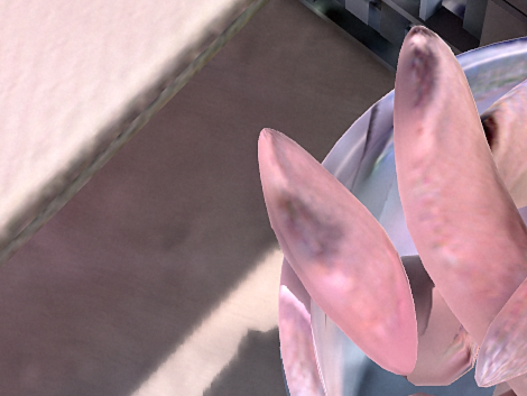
Could you tell me how long the sweet potato @ [327, 252] is in the real world?
[A] 0.059 m
[B] 0.090 m

B

Tell me the width of the sweet potato @ [327, 252] in the real world.
[A] 0.015 m
[B] 0.003 m
[C] 0.031 m
[D] 0.007 m

C

Estimate how far from the lens the sweet potato @ [327, 252] is.
[A] 0.335 m
[B] 0.160 m
[C] 0.077 m

A

